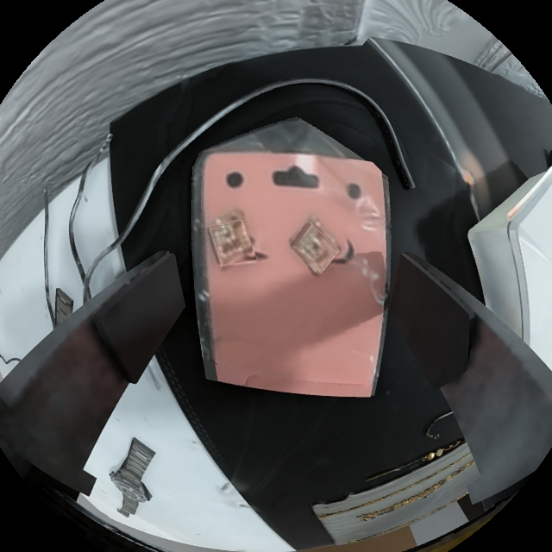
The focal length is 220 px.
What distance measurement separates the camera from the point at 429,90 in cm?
7.6

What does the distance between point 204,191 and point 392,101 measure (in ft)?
0.345

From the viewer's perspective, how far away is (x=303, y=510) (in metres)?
0.106

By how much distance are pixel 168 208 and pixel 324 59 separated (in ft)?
0.375

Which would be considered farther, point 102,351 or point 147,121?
point 147,121

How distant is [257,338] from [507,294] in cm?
11.9

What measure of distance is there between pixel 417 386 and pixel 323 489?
99 mm

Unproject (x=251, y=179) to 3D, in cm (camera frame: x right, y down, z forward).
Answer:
(-1.0, -3.8, 8.2)

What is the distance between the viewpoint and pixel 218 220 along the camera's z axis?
0.274ft

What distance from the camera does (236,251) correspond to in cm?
8.1

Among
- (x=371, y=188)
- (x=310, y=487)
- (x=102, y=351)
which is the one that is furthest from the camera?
(x=310, y=487)

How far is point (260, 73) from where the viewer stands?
81mm

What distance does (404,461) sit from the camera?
98 mm

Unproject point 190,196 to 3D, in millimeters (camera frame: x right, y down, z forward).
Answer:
(-37, -35, 88)

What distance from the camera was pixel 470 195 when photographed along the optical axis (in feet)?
0.268

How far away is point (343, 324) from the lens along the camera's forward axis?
3.36 inches
